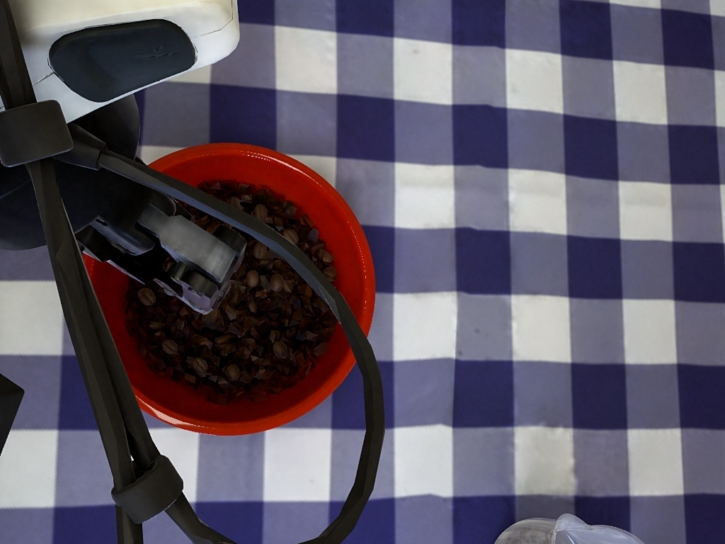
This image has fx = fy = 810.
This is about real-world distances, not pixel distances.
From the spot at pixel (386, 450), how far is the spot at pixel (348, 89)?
Roughly 23.7 centimeters.
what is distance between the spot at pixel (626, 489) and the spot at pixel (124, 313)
It comes to 34.4 centimeters.
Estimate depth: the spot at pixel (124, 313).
I'd say 46.9 centimeters.
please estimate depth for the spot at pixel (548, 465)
Estimated at 52.8 centimeters.
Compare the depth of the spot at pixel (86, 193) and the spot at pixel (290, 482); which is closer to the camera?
Pretty sure it's the spot at pixel (86, 193).
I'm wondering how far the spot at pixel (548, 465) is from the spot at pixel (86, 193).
That's roughly 38.2 centimeters.
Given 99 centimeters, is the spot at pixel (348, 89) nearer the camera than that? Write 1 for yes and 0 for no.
1
